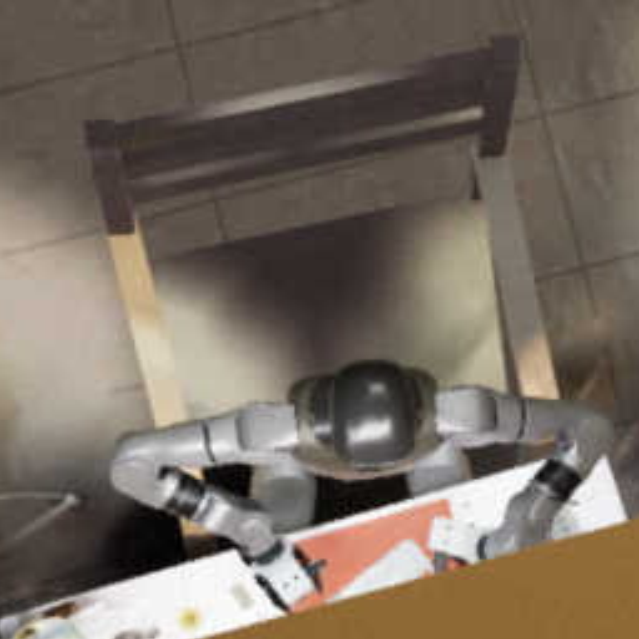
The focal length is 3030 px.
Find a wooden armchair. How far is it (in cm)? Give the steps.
Location: (203, 323)
Opposite edges: (114, 262), (521, 218)
Apparent size = √((521 - 114)² + (262 - 218)²) = 409 px
True size ≈ 62.1 cm
Depth = focal length × true size / apparent size = 3030 × 62.1 / 409 = 460.1 cm
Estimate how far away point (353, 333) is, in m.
4.836
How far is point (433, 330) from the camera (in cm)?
484.9
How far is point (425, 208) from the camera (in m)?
4.890
